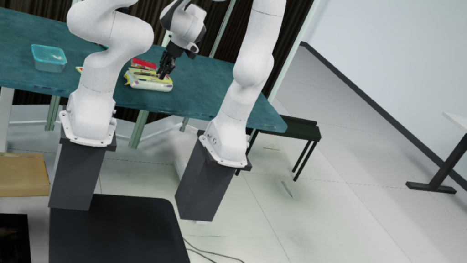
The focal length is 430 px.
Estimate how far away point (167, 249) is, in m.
1.854
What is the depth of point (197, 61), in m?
2.367
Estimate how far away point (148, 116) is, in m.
2.682
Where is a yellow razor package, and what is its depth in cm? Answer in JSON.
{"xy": [153, 77], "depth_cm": 183.9}
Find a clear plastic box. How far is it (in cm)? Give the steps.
Position in the image: (37, 65)
Edges: (32, 61), (61, 70)
Size in pixels = √((61 − 32)² + (70 − 61)²) = 30 px
True size ≈ 11.1 cm
Depth = focal length × true size / size in pixels = 430 × 11.1 / 30 = 159.1 cm
